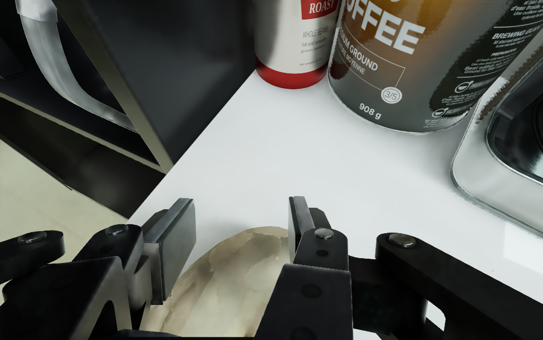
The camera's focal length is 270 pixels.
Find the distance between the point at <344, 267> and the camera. In this image, the depth of the point at <344, 267> is roughly 5.8 cm.
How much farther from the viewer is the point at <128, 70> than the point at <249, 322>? The depth of the point at <128, 70> exceeds that of the point at <249, 322> by 4.9 cm.
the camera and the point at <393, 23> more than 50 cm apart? Nope
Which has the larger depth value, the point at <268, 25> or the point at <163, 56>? Between the point at <268, 25> and the point at <163, 56>, the one lying at greater depth is the point at <268, 25>.
